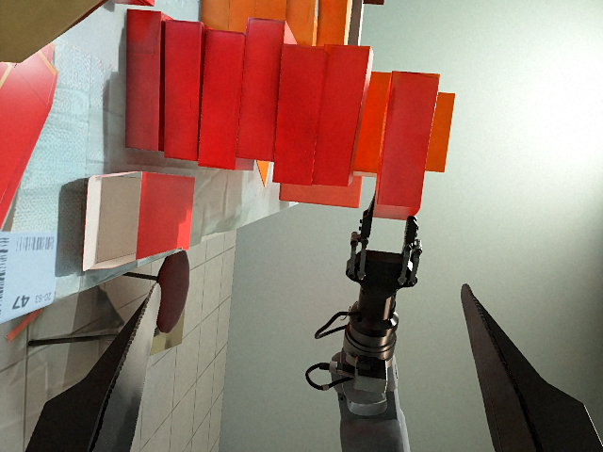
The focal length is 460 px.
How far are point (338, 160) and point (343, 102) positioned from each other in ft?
0.210

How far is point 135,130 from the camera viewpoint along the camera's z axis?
0.533 metres

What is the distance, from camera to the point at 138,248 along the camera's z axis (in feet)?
1.643

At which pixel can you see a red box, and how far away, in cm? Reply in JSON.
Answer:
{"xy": [408, 165], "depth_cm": 49.7}

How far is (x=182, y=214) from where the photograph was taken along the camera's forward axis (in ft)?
2.008

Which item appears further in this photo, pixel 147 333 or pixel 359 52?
pixel 359 52

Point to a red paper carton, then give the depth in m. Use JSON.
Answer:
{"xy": [112, 220], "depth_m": 0.526}

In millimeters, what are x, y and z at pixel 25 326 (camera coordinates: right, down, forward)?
(-794, 289, 1315)

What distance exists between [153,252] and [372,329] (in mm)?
300

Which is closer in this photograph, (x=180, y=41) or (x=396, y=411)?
(x=180, y=41)

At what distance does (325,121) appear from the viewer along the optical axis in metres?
0.508

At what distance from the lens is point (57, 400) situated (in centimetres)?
8.6

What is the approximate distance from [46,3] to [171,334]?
1420 millimetres

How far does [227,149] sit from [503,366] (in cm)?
46.7

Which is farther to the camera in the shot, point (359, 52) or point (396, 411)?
point (396, 411)

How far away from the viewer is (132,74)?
52.1 cm

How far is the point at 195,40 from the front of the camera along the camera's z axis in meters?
0.508

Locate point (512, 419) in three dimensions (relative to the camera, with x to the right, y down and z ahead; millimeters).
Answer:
(41, 38, 89)

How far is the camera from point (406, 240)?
22.15 inches
